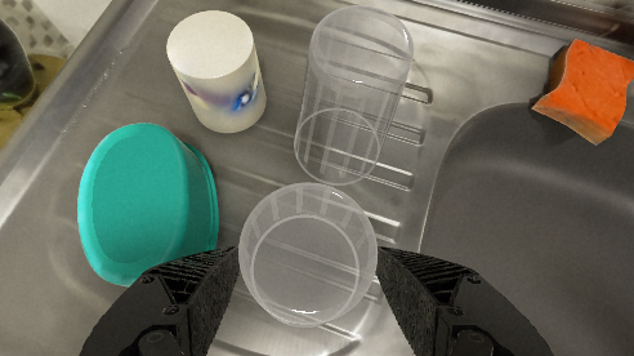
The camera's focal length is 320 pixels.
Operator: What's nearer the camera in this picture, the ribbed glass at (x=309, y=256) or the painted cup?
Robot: The ribbed glass.
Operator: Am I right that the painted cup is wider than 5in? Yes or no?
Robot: No.
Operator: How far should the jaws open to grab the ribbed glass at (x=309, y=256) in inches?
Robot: Around 2.4in.
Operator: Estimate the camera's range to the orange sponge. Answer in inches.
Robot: Around 12.7in.
